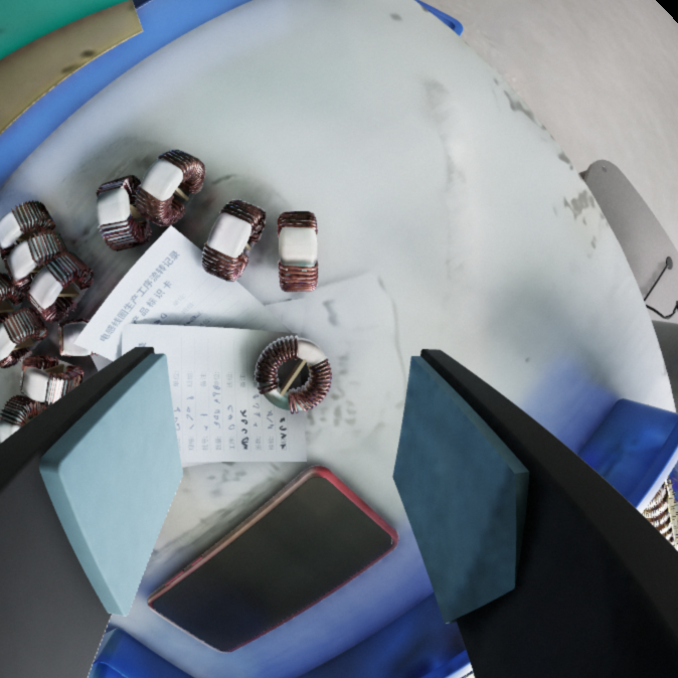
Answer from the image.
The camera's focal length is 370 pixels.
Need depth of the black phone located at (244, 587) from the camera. 18.7 cm.
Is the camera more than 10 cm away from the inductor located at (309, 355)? Yes.
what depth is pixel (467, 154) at 18.5 cm.
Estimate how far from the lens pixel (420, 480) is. 5.9 cm.
